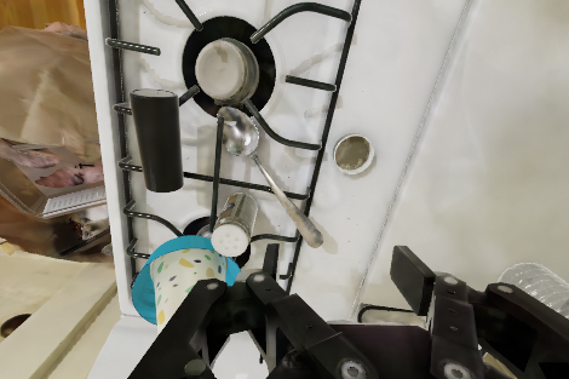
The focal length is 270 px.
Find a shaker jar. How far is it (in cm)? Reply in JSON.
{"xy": [243, 213], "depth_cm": 31.0}
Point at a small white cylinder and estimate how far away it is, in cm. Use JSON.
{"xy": [357, 158], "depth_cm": 31.4}
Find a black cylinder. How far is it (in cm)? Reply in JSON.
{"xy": [161, 108], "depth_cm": 23.3}
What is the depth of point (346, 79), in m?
0.281
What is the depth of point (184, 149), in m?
0.337
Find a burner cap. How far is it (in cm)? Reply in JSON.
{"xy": [226, 85], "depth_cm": 28.9}
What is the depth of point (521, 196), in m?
0.320
